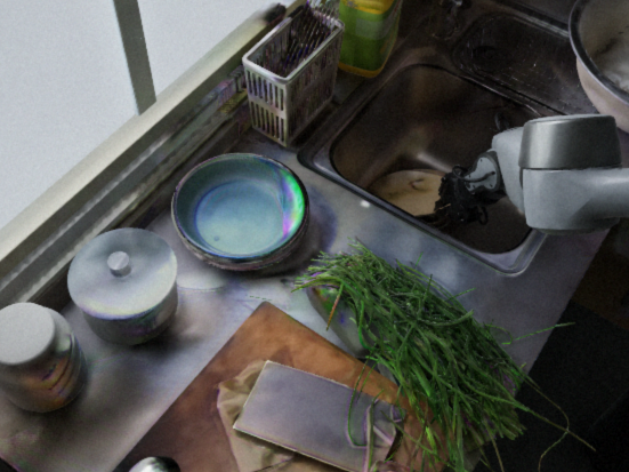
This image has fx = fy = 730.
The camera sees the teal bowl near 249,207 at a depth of 112 cm.
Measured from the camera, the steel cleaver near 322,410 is 92 cm away.
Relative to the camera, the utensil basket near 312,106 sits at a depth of 122 cm.
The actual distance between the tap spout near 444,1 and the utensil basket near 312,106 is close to 35 cm.
